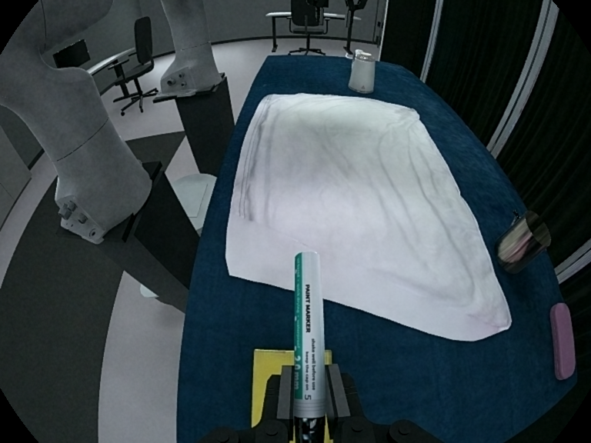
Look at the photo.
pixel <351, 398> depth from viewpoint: 3.3 inches.
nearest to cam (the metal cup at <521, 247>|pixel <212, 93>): The metal cup at <521, 247>.
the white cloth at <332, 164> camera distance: 14.4 inches.
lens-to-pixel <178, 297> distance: 21.1 inches.
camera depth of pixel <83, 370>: 25.4 inches.
